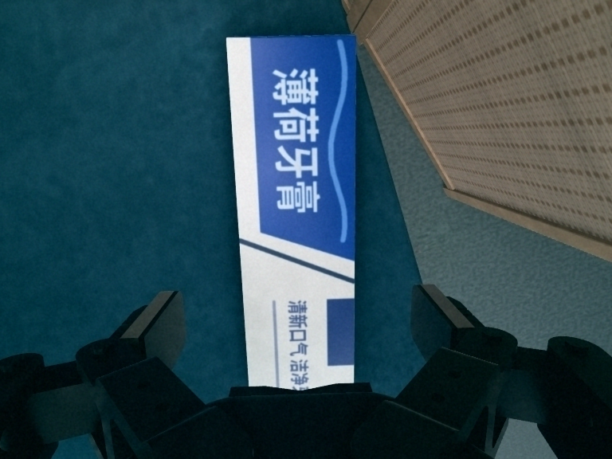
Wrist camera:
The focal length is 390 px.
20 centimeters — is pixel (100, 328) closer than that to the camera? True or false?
False
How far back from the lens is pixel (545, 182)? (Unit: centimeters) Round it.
Estimated at 52 centimeters.
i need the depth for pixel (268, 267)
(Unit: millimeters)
It's roughly 222 millimeters from the lens.
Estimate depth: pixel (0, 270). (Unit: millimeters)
Roughly 249 millimeters.
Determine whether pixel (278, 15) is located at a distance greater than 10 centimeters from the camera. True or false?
True
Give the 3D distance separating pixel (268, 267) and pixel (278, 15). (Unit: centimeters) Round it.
Looks like 14 centimeters.
